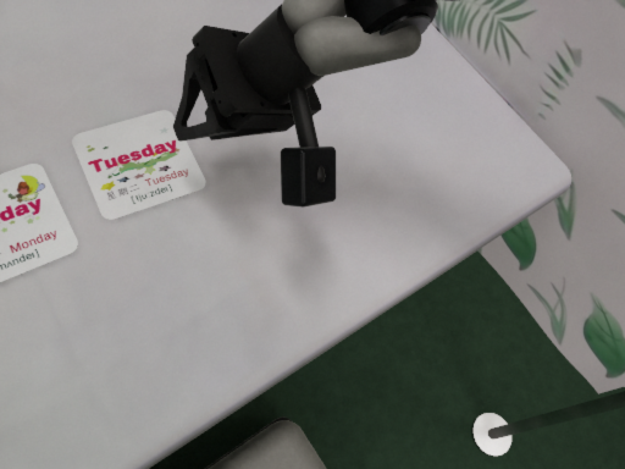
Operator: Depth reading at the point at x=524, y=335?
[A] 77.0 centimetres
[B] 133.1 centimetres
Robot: B
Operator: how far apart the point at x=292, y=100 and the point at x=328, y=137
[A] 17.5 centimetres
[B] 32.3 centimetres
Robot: A
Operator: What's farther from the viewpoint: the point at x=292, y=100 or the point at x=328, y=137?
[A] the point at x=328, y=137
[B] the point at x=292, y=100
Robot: A
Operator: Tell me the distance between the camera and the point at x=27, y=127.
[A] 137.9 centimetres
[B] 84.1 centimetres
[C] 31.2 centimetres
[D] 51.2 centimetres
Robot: D
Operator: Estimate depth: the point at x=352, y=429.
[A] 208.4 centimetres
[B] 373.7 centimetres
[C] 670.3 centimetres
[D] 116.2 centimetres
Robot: D
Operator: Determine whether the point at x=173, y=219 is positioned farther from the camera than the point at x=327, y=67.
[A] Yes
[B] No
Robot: A
